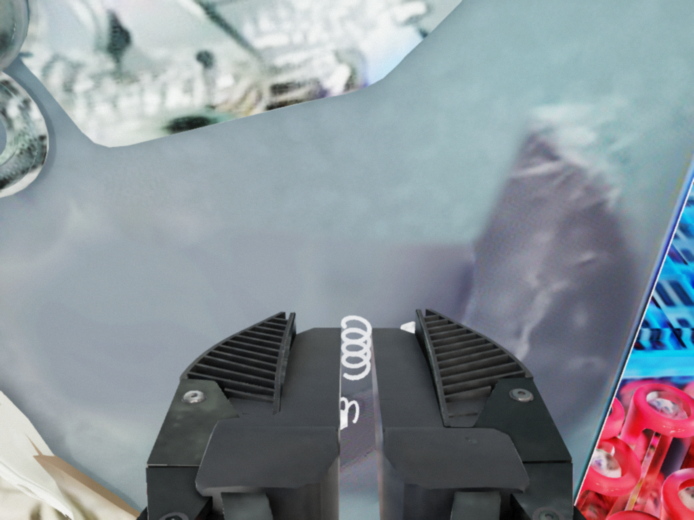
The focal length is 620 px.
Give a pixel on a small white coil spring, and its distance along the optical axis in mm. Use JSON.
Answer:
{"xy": [366, 358], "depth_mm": 196}

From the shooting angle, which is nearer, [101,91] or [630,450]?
[101,91]

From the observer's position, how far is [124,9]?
0.602ft

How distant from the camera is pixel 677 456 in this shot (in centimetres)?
55.2

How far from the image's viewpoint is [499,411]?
13.9 centimetres

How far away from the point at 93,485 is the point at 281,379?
21.0 centimetres

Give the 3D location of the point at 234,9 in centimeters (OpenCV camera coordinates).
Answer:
(-3.3, -7.4, 18.4)

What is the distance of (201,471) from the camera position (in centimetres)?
12.0

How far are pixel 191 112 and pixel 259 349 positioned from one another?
85 millimetres

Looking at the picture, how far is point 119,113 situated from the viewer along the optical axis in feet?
0.661

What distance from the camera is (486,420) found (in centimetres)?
13.6

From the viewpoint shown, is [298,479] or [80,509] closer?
[298,479]

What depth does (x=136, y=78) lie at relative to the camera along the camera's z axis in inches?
7.68

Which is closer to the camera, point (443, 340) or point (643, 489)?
point (443, 340)

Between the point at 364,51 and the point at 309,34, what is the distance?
0.017 meters

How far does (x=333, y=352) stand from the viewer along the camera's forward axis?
177 mm

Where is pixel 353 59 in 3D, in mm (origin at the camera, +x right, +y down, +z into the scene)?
(2, -62, 192)

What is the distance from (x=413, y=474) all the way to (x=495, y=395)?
0.117 feet
